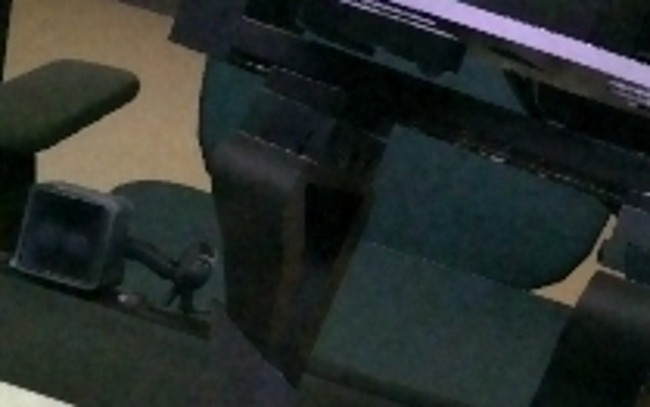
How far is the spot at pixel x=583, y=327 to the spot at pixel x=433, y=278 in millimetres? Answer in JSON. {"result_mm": 928}
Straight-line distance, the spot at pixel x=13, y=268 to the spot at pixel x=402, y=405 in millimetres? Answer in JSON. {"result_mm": 217}
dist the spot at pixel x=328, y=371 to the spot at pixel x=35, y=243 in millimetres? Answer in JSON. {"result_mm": 163}
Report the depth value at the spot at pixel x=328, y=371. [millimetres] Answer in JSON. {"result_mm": 614}
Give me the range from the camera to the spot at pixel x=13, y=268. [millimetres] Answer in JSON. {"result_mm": 644}
